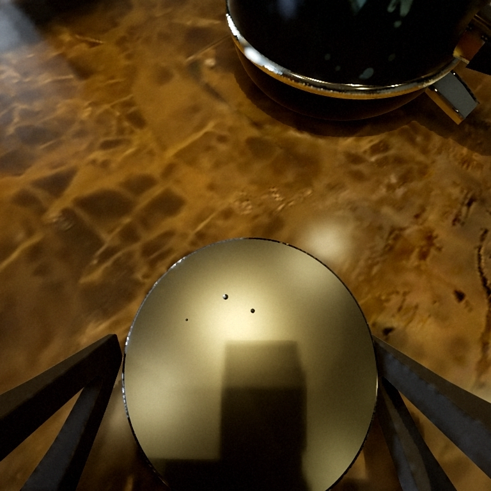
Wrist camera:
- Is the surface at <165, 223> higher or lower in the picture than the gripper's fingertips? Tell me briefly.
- The surface at <165, 223> is higher in the picture.
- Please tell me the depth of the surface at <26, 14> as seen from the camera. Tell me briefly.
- 8.6 inches or so.
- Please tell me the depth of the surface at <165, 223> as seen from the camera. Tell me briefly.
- 5.9 inches or so.
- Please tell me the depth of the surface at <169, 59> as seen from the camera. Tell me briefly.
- 7.8 inches or so.
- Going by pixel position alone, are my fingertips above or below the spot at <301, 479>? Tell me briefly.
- In the image, the fingertips are above the spot at <301, 479>.
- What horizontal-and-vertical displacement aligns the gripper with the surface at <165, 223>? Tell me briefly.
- The offset is 1.8 inches left and 1.2 inches up.
